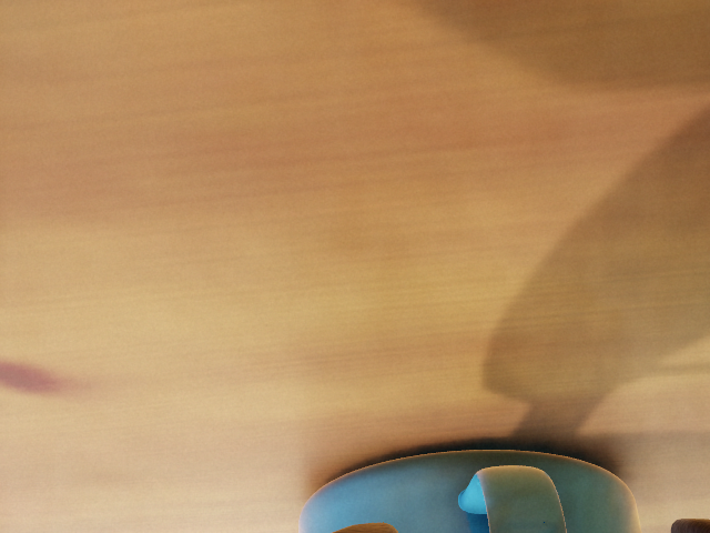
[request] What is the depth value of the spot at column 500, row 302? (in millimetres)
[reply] 125 mm
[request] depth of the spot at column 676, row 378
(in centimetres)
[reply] 14.9 cm
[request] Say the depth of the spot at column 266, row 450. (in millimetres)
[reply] 175 mm
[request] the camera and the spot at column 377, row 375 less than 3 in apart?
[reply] nope
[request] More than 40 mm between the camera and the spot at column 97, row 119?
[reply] yep
